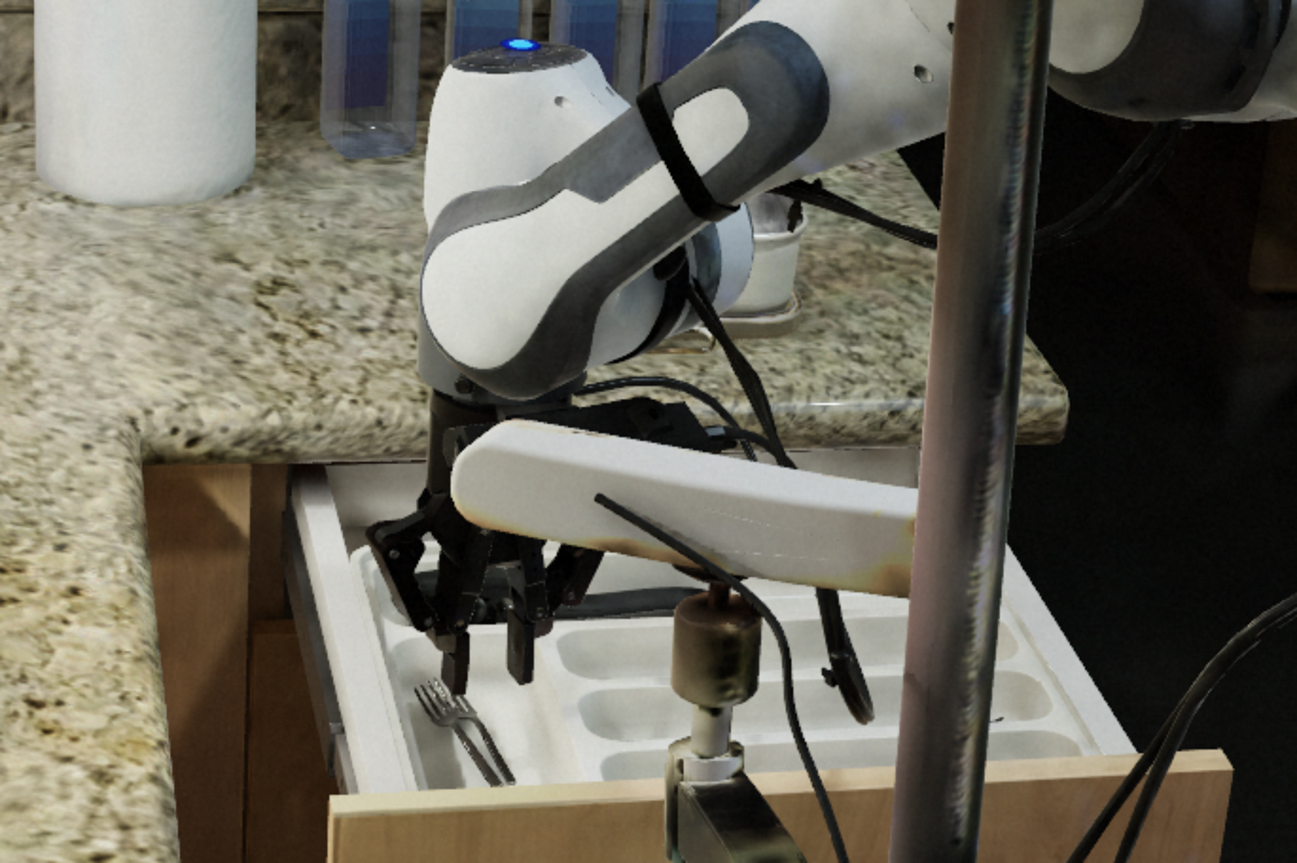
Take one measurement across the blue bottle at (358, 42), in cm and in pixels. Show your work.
Physical span ~ 6.9 cm
Edge pixels: (322, 41), (420, 45)
Apparent span = sqrt((420 - 322)**2 + (45 - 41)**2) = 98 px
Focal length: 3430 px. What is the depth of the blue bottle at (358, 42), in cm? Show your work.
Distance from the camera = focal length * physical span / apparent span = 3430 * 6.9 / 98 = 241.5 cm
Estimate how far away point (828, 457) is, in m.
2.160
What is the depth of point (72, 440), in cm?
193.0
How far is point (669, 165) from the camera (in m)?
1.523
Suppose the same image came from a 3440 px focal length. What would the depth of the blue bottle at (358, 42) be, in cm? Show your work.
Distance from the camera = focal length * physical span / apparent span = 3440 * 6.9 / 98 = 242.2 cm
